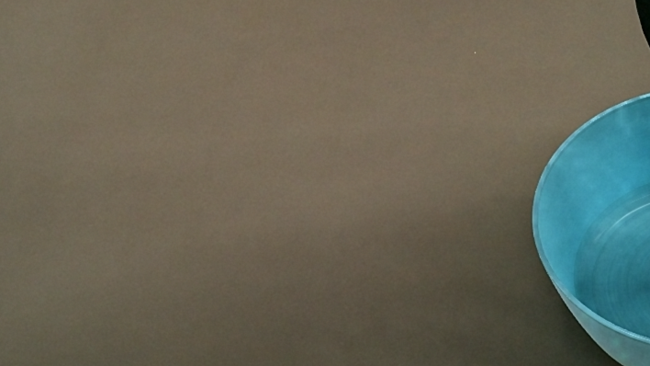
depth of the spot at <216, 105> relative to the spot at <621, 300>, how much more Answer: 5 in
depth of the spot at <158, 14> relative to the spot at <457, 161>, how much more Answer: 4 in
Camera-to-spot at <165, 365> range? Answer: 21 in
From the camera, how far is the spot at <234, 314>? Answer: 21 in
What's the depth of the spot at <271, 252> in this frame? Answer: 22 in
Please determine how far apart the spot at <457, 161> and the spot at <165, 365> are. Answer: 6 in
